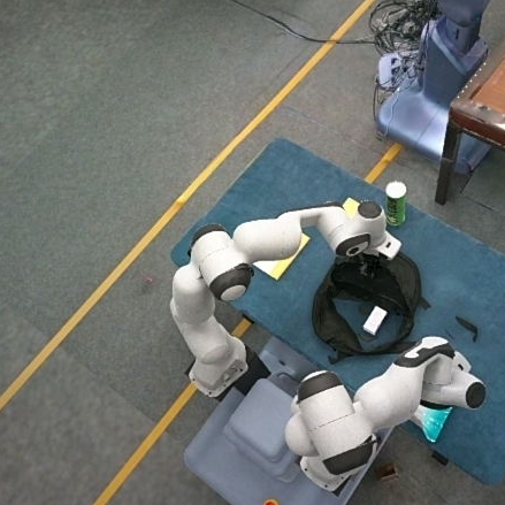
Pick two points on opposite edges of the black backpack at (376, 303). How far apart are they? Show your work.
Actual size ≈ 38.9 cm
Edge pixels: (311, 314), (421, 296)
Size in pixels = √((421 − 311)² + (314 − 296)²) = 111 px
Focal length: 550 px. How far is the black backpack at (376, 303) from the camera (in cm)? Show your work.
Distance from the camera = focal length × actual size / size in pixels = 550 × 38.9 / 111 = 192.7 cm
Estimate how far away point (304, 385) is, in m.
1.18
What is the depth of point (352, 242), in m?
1.56
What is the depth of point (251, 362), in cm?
201.9
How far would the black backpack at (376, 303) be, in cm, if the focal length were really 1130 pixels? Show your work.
Distance from the camera = focal length × actual size / size in pixels = 1130 × 38.9 / 111 = 396.0 cm
